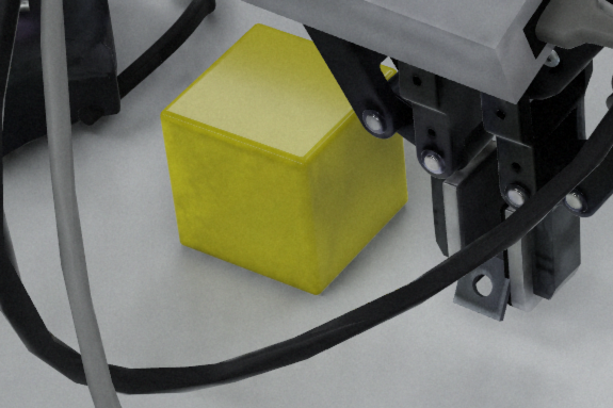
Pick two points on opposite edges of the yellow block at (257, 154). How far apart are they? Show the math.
Real size ≈ 6.8 cm
Opposite edges: (190, 83), (354, 257)
Size in pixels = √((354 − 190)² + (257 − 83)²) = 239 px
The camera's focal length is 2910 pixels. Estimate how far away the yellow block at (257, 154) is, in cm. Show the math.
Depth = focal length × real size / size in pixels = 2910 × 6.8 / 239 = 82.8 cm
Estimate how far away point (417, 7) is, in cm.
60.3
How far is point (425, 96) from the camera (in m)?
0.749
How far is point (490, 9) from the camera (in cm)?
59.8
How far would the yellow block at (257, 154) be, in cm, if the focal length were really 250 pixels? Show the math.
Depth = focal length × real size / size in pixels = 250 × 6.8 / 239 = 7.1 cm
